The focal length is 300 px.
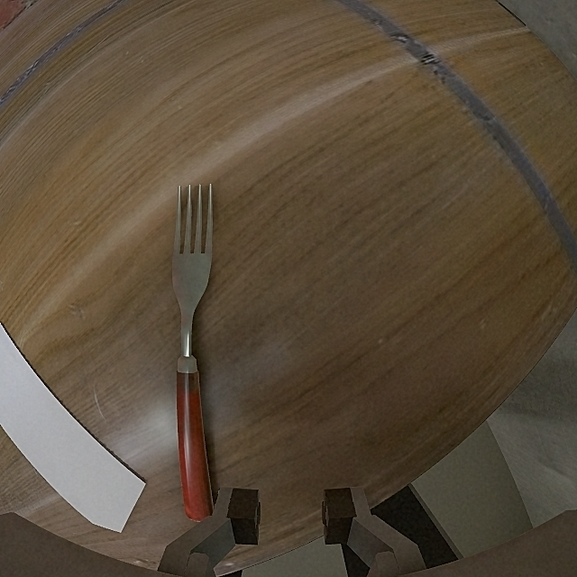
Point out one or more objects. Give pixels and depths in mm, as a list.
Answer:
- fork (195, 276): 147 mm
- white paper strip (28, 429): 143 mm

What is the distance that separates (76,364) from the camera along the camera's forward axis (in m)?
0.15

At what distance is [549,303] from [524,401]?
79.7 centimetres

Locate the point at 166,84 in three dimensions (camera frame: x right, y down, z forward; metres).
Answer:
(-0.084, -0.141, 0.160)

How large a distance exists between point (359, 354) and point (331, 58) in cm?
19.2

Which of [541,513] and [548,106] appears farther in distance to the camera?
[541,513]

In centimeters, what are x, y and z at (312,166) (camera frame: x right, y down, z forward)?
(1.3, -6.7, 15.4)

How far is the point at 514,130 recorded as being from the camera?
0.514ft

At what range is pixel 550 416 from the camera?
21.40 inches

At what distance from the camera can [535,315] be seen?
0.484 feet

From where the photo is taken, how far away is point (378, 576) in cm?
5.2

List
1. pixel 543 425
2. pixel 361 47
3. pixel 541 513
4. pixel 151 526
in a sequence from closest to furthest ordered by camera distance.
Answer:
1. pixel 151 526
2. pixel 361 47
3. pixel 543 425
4. pixel 541 513

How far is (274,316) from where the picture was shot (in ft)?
0.49

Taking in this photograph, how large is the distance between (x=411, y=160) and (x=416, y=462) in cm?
17.8

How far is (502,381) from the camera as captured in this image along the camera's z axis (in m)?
0.14

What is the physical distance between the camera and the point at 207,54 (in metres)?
0.16

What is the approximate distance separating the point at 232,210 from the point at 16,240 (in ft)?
0.56

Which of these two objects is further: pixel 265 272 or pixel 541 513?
pixel 541 513
